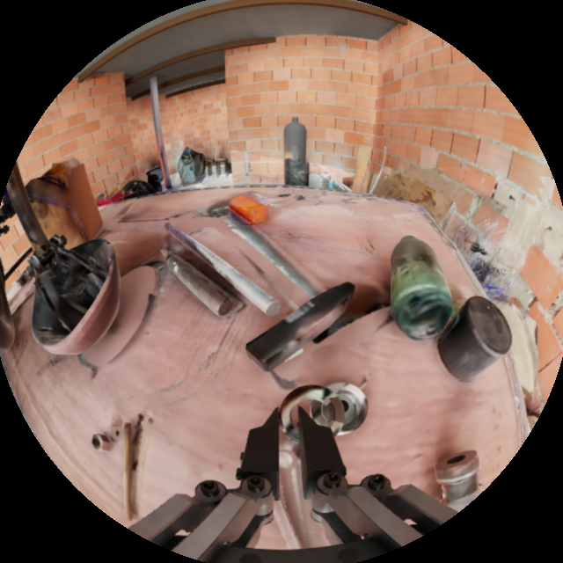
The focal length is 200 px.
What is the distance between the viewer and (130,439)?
8.5 centimetres

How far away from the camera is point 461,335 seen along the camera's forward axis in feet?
0.36

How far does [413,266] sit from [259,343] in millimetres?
145

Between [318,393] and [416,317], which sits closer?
[318,393]

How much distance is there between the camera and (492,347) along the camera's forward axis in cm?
8.4

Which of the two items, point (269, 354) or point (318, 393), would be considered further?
point (269, 354)

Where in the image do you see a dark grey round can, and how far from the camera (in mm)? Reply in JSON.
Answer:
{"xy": [464, 359], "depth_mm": 106}

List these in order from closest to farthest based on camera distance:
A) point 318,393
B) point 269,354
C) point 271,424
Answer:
point 271,424
point 318,393
point 269,354

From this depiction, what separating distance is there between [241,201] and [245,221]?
3.8 cm

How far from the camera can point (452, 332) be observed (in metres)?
0.12

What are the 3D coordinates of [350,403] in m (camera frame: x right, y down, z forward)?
(0.049, 0.086, 0.118)

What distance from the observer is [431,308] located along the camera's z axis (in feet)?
0.43

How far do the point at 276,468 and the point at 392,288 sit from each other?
167 mm

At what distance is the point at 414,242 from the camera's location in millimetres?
181

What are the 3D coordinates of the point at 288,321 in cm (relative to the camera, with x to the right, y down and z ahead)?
(0.5, 3.0, 14.9)

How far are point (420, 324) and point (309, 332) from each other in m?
0.10

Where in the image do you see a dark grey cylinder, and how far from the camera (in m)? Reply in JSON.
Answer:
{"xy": [178, 266], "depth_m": 0.207}

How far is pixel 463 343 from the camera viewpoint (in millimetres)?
108

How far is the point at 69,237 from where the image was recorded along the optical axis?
258mm

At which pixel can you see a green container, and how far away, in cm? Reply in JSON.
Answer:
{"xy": [420, 263], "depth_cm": 15.1}
